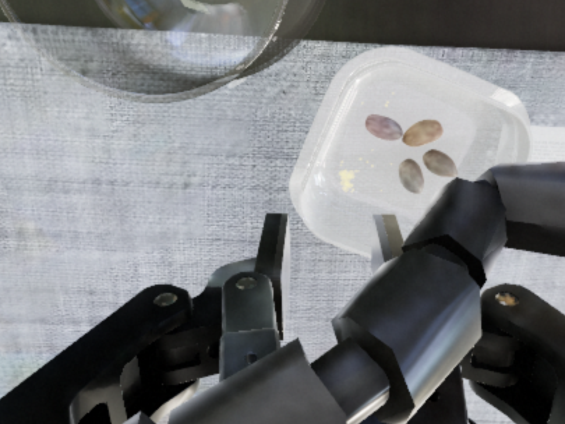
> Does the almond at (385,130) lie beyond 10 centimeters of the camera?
Yes.
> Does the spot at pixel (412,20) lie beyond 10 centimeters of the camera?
Yes.
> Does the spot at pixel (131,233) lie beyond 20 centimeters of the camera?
Yes.
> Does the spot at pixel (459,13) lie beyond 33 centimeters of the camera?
No.
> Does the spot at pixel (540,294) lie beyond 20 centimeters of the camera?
Yes.
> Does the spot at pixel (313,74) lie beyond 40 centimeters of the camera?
No.
